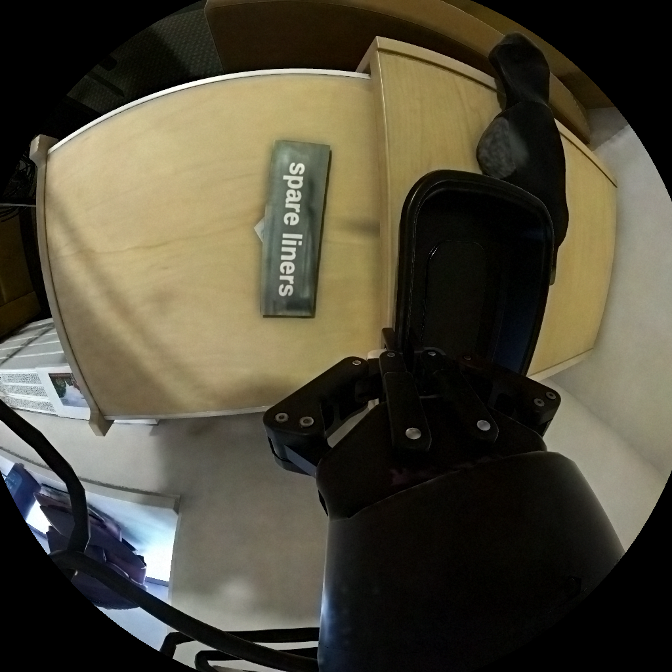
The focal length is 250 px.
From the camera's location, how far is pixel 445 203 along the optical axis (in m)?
0.144

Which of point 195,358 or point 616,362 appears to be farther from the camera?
point 616,362

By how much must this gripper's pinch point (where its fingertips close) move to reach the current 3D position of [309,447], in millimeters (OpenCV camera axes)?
(-50, 36, -88)

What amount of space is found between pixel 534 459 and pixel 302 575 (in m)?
0.261

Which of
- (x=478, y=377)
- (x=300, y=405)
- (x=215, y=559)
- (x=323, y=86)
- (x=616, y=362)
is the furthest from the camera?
(x=616, y=362)

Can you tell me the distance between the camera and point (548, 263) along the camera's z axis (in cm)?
14.5

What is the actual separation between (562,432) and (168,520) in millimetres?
652

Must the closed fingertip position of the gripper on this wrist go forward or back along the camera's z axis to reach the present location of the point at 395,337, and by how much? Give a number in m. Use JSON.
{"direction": "back", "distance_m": 0.033}

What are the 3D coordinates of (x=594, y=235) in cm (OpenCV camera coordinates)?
(42.8, -16.6, 22.8)

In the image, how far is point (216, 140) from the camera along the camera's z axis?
5.84 inches

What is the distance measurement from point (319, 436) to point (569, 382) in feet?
2.163

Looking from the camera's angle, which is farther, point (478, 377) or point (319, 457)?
point (478, 377)

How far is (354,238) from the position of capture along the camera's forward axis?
21.1 cm

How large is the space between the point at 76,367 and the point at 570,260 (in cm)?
66.8

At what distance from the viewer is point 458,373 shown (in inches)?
3.76

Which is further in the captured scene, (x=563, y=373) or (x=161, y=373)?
(x=563, y=373)

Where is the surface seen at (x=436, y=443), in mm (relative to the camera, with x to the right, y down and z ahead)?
(33, 35, 71)

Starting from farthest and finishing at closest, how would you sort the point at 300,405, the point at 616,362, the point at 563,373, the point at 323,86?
the point at 563,373 → the point at 616,362 → the point at 323,86 → the point at 300,405

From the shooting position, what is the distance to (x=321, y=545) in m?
0.199

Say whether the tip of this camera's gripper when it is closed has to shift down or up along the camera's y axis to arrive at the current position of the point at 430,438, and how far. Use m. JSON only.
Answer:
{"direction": "down", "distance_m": 0.028}

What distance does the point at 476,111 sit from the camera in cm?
14.1

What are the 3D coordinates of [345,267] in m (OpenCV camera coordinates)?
(0.009, -0.062, 0.220)

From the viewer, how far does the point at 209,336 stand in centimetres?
21.6

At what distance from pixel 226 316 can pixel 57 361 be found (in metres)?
0.455

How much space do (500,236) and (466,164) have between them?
72 mm

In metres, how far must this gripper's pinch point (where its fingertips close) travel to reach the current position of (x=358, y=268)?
0.087

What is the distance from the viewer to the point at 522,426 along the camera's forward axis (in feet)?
0.230
